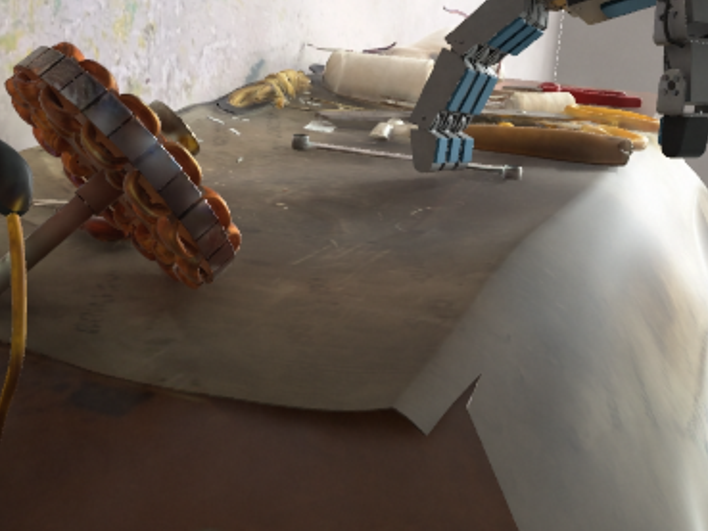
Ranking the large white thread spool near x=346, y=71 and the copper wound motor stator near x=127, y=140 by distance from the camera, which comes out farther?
the large white thread spool
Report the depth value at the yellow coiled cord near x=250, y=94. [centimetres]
91cm
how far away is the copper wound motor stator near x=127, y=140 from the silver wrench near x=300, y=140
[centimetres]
43cm
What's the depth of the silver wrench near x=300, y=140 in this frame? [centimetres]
80cm
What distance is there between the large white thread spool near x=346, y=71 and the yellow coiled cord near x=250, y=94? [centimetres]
14cm
